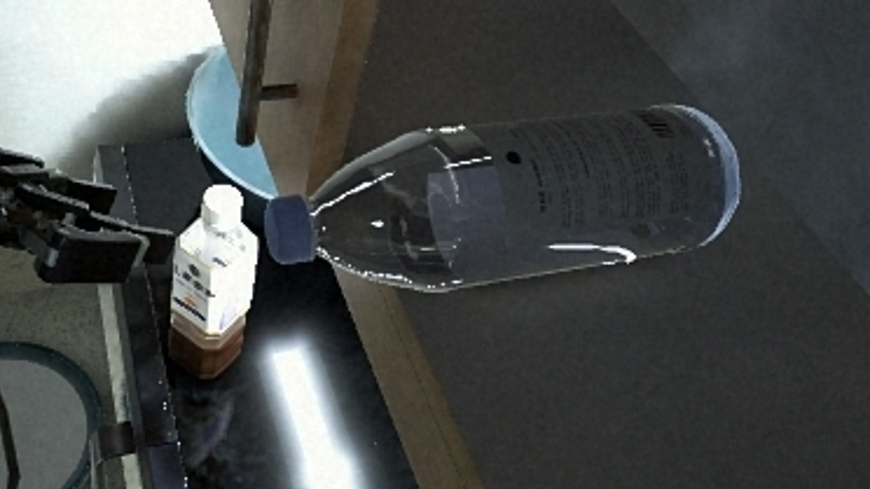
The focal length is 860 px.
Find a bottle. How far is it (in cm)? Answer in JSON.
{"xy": [211, 335], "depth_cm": 75.7}
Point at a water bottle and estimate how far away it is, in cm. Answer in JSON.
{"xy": [459, 218], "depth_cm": 39.3}
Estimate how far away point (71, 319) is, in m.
1.156
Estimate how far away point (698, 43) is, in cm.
61.0
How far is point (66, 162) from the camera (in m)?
1.048
